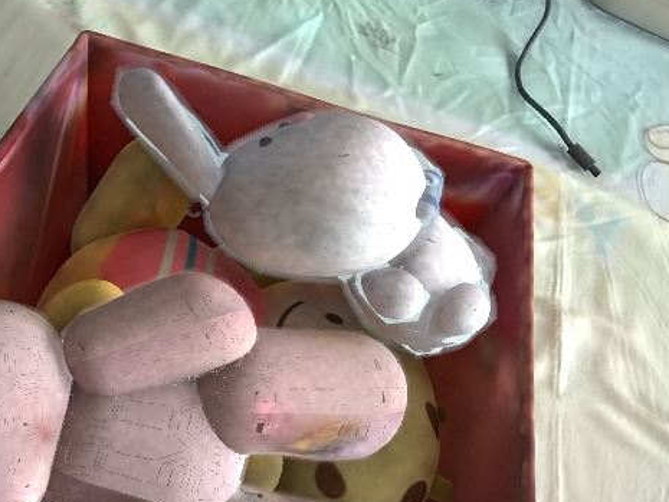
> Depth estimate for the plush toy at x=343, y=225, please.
21.3 centimetres.
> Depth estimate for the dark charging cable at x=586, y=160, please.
48.6 centimetres.
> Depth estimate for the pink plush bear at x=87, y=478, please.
17.5 centimetres.
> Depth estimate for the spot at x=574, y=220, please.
46.5 centimetres.
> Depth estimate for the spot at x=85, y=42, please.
26.8 centimetres.
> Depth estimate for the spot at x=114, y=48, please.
27.1 centimetres.
